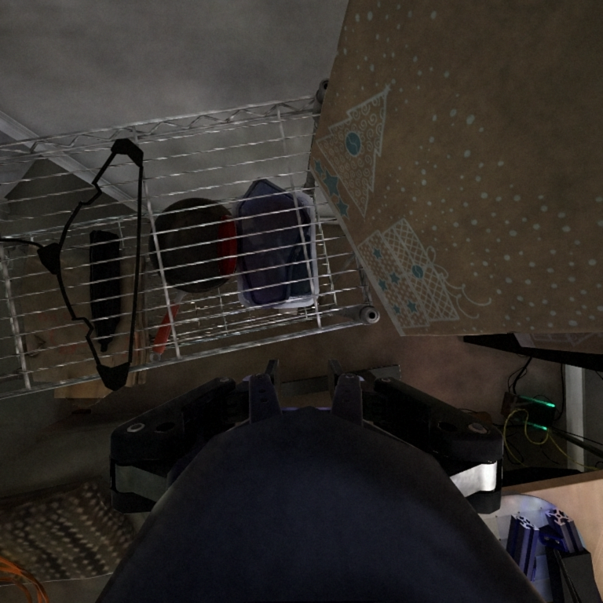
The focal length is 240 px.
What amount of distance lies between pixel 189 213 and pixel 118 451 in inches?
28.32

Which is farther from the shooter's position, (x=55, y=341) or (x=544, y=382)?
(x=544, y=382)

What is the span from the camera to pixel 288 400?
1.38 metres

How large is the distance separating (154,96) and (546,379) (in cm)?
223.0

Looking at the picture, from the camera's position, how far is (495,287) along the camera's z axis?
0.21 m

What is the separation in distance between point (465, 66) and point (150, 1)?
0.52m

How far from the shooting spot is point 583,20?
11.6 centimetres

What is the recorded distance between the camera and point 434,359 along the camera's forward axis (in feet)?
4.64

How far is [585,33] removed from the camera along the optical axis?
0.12m

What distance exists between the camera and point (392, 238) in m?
0.29

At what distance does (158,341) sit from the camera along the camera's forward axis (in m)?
0.60

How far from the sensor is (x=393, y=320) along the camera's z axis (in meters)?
0.37

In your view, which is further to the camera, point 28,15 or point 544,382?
point 544,382

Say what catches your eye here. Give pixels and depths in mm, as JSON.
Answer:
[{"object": "black clothes hanger", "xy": [49, 255], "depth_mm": 371}, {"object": "wire rack", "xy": [359, 315], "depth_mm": 399}]

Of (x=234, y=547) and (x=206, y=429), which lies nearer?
(x=234, y=547)

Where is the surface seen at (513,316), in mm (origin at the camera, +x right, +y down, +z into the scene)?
(182, 13, 205)

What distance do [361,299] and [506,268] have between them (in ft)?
4.02

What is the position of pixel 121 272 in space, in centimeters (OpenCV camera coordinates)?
(-49.8, -7.9, 66.0)
